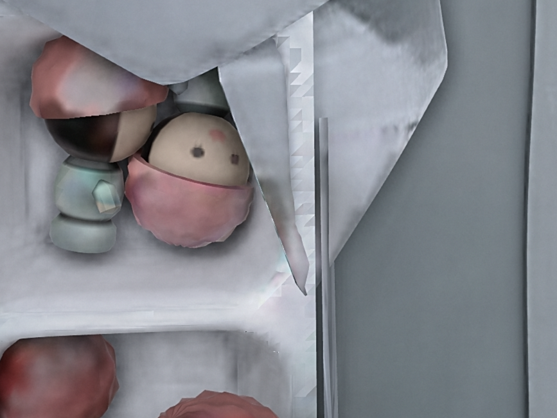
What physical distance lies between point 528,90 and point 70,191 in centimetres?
7.6

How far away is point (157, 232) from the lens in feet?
0.419

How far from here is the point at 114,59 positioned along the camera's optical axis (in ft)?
0.358

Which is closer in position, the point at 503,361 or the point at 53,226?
the point at 53,226

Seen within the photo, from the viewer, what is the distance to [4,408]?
12.5 cm

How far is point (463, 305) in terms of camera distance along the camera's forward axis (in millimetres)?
150

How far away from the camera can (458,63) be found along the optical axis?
14.5 centimetres

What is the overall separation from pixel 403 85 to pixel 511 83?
0.095ft

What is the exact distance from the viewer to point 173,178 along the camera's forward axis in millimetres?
124

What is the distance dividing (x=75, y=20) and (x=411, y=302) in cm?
7.3

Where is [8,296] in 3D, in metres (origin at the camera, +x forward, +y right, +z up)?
(0.117, -0.036, -0.012)

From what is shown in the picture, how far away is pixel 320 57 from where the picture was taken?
0.117 metres

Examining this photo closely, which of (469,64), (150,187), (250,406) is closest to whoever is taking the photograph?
(250,406)

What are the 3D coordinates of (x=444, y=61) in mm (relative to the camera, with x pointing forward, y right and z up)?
(134, 25, 22)

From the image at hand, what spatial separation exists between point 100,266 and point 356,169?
0.135 feet

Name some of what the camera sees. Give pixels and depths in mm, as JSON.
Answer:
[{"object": "figurine", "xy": [91, 93], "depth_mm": 119}]

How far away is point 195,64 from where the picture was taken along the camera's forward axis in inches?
4.33

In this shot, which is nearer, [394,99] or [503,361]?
[394,99]
